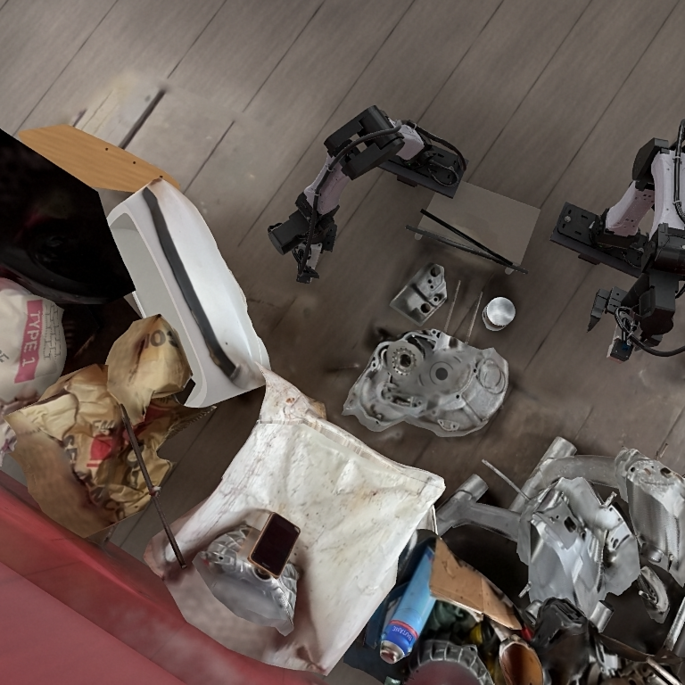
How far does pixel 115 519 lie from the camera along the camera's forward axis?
2.128m

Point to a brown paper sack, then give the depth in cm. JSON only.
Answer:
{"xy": [76, 433], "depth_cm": 211.2}

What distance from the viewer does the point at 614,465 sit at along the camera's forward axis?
7.695 ft

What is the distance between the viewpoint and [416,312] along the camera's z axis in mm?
2446

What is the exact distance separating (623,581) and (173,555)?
926mm

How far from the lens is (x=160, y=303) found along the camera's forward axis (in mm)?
2453

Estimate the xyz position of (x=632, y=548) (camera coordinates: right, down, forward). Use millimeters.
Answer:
(585, 414, 2170)

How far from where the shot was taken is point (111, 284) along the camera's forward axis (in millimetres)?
2245

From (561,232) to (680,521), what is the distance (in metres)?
0.671

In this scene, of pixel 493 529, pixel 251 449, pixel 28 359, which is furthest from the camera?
pixel 493 529

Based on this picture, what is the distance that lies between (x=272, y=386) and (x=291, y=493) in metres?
0.208

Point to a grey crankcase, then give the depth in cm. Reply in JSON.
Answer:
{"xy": [418, 386], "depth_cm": 237.1}

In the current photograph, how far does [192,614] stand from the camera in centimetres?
197.7

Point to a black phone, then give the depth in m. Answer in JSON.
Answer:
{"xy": [272, 547], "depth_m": 1.974}

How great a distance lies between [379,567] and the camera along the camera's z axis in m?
1.990

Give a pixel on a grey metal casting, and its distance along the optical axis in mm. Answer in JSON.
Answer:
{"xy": [418, 301], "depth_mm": 2450}

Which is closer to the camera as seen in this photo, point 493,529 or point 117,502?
point 117,502

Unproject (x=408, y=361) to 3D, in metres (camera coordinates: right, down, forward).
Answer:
(0.146, 0.042, 2.371)

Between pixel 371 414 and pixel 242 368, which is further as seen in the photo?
pixel 371 414

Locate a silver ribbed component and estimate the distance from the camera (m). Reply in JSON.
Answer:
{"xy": [233, 578], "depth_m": 1.888}

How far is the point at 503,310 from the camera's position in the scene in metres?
2.406

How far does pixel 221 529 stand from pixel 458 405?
25.72 inches
